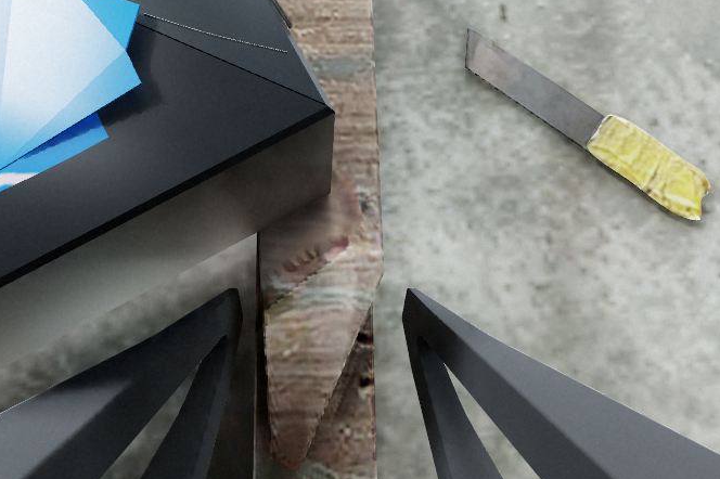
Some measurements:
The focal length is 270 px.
Input: I want to know the distance between the gripper fingertips and the scraper blade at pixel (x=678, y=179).
Output: Approximately 15.4cm.
Input: Should the hand be moved left or right to match up with pixel (x=427, y=147)?
Output: Right.
Input: In order to align with pixel (x=499, y=44), should the arm translate left or right?
Output: Right.
Input: Which vertical adjustment, up or down in the camera picture, aims the jaws straight at pixel (x=499, y=44)?
Output: Up.
Input: Relative to the gripper, where exactly is pixel (x=333, y=176): left/right, above/below, ahead/behind?
Output: Right by 0.3cm, then up by 4.1cm, then forward by 1.1cm.
Input: How far does the arm still need to advance before the fingertips are even with pixel (x=499, y=44)?
Output: Approximately 7.5cm.
